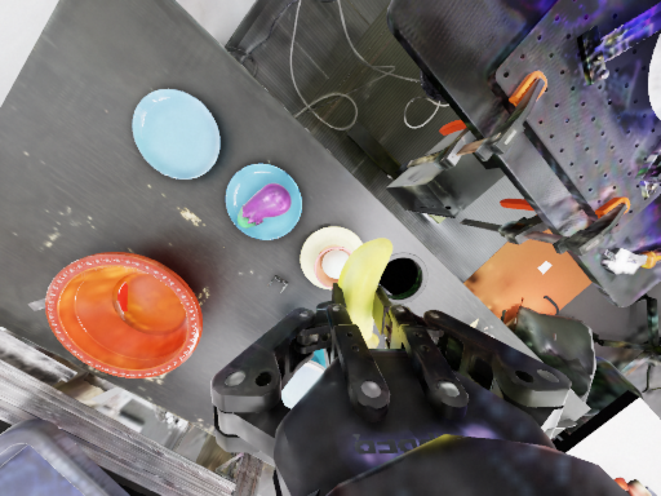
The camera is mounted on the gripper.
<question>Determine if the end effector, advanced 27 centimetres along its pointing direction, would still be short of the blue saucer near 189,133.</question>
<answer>no</answer>
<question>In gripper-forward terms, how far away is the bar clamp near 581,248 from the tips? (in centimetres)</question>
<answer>about 10.2 centimetres</answer>
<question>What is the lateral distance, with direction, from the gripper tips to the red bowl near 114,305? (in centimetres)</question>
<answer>left 32.6 centimetres</answer>
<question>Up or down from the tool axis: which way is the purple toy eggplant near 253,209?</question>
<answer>up</answer>
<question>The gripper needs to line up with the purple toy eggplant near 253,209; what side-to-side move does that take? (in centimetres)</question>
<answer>left 10.8 centimetres</answer>
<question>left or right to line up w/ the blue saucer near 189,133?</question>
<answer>left</answer>
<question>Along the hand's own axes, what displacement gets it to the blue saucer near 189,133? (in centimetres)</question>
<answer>left 18.7 centimetres / up 15.2 centimetres / forward 14.0 centimetres</answer>
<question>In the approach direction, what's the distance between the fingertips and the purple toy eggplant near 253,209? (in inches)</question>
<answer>about 4.4 inches</answer>
